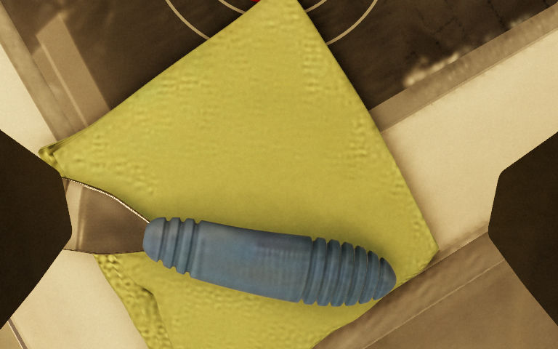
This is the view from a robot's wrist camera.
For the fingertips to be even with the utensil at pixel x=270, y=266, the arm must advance five centimetres.
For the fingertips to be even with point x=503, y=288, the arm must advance thirteen centimetres.
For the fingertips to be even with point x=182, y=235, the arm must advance six centimetres.
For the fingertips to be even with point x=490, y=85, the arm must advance eleven centimetres.
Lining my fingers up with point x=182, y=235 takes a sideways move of three centimetres left.
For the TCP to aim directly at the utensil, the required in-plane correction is zero centimetres left and five centimetres down.
